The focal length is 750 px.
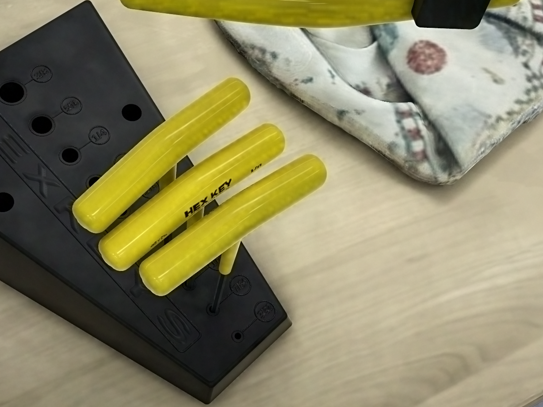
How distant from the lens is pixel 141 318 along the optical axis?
13.10 inches

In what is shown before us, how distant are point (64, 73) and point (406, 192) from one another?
7.41 inches

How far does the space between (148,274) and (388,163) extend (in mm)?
202

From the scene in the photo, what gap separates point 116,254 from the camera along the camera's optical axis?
0.246m

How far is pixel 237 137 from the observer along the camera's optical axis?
1.360 feet

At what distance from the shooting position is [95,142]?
36.2 centimetres

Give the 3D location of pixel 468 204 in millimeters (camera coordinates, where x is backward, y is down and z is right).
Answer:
(-403, 0, 106)

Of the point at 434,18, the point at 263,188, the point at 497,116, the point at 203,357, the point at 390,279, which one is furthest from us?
the point at 497,116

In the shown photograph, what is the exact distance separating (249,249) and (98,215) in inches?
5.66

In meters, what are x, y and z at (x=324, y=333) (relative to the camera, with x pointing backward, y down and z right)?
(-0.359, 0.063, 0.026)

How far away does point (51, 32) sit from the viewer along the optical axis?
1.249 ft

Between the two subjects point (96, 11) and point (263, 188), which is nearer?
point (263, 188)

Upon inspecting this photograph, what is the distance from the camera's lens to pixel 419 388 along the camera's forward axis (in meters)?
0.349

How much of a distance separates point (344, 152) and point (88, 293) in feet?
0.531

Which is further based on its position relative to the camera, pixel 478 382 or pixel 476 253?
pixel 476 253

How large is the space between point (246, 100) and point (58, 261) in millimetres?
122

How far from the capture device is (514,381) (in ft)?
1.161

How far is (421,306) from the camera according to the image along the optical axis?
1.214ft

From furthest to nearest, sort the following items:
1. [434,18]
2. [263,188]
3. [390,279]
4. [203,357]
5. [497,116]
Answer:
[497,116]
[390,279]
[203,357]
[263,188]
[434,18]

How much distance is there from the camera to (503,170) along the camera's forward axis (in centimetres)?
41.6

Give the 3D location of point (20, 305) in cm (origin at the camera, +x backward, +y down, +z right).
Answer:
(-35.6, 4.8, -11.9)

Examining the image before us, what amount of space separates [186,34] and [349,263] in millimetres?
175

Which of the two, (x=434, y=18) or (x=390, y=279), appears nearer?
(x=434, y=18)
